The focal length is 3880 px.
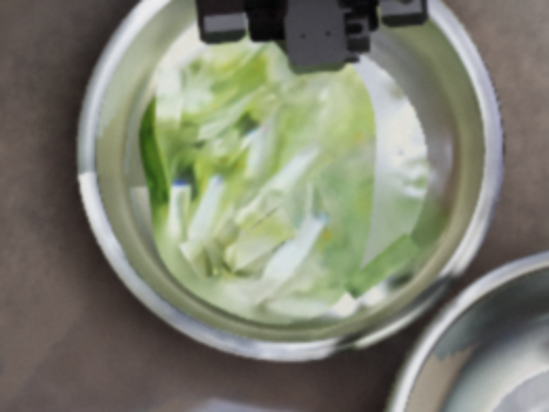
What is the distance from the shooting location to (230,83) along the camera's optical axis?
3.236m

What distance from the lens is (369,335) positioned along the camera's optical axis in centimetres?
313.7

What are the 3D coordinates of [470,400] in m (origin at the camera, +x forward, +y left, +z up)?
(3.198, -0.161, -0.160)

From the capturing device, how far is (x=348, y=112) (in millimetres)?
3233

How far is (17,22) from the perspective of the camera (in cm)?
328.8

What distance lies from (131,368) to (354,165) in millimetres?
251

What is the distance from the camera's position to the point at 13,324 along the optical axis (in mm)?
3237

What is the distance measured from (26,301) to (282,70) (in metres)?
0.288

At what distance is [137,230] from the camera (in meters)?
3.228

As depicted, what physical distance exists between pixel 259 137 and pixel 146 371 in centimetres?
21.6

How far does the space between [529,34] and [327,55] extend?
264mm

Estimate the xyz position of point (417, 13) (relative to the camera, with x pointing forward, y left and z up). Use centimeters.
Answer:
(313.3, -11.5, 15.5)

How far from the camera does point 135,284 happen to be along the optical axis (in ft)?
10.325

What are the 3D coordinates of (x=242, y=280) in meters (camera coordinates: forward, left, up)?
(3.200, 0.026, -0.061)

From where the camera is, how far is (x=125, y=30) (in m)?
3.188

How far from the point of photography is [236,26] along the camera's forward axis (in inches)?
123.27
